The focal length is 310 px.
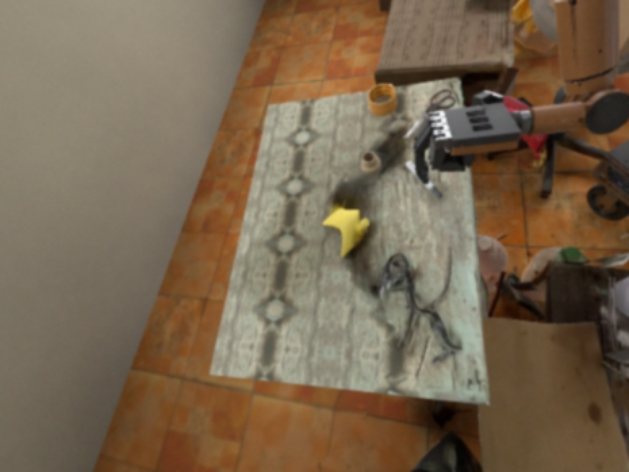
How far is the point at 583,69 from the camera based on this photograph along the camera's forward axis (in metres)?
0.498

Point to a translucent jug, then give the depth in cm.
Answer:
[537, 263], 104.1 cm

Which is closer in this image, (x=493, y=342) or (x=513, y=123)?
(x=513, y=123)

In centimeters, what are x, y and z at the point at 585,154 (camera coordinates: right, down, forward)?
(129.0, -37.9, 129.0)

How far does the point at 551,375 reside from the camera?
0.752 m

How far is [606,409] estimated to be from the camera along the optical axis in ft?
2.426

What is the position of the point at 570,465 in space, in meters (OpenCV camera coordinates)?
(0.652, 0.563, 0.693)

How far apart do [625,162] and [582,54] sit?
2.418 feet

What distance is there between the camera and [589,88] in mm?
511

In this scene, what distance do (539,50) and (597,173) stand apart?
102.2cm

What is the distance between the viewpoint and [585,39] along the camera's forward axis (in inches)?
18.69

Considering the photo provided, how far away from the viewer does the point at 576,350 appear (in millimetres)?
787

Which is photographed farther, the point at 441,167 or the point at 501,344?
the point at 501,344

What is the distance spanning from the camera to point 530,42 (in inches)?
60.08

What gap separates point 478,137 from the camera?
0.530 m

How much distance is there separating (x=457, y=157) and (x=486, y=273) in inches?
23.15

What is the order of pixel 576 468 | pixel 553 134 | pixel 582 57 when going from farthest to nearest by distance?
1. pixel 553 134
2. pixel 576 468
3. pixel 582 57

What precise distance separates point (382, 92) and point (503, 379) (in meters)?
0.853
